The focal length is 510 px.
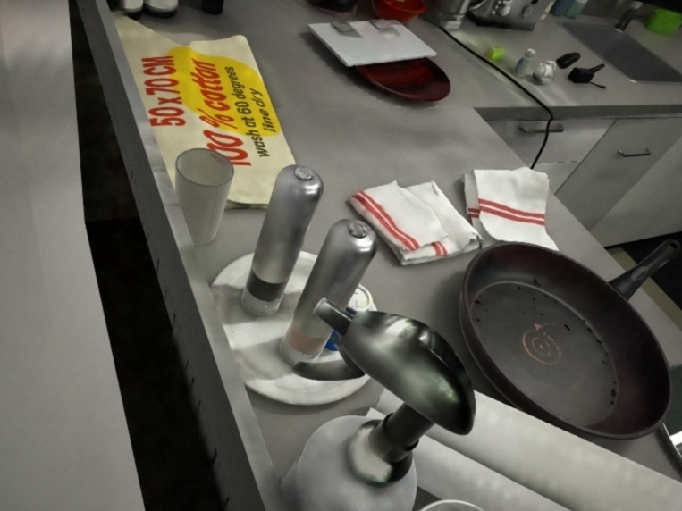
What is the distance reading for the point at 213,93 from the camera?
910 millimetres

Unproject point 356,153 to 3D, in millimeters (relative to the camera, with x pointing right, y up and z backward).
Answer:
(27, 190, -949)

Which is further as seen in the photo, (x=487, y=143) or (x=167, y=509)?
(x=167, y=509)

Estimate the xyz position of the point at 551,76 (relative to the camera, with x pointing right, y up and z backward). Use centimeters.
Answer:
(56.8, 48.6, -141.7)

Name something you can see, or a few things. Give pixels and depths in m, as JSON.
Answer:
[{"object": "black pan", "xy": [540, 353], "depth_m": 0.750}, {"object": "silver grinder", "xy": [259, 297], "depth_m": 0.609}]

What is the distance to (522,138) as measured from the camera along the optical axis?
1.465 meters

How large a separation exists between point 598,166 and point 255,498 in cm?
175.3

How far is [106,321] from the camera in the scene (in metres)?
1.556

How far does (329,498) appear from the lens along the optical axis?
1.259 feet

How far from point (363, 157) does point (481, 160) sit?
0.914 ft

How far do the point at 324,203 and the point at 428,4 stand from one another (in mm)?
958

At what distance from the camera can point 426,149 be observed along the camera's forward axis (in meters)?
1.034

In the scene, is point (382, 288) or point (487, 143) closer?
point (382, 288)

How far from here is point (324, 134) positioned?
957mm

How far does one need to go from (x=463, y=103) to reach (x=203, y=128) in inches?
26.51

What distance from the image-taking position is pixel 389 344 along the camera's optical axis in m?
0.294

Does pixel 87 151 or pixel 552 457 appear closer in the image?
pixel 552 457

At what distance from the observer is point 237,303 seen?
2.103 ft
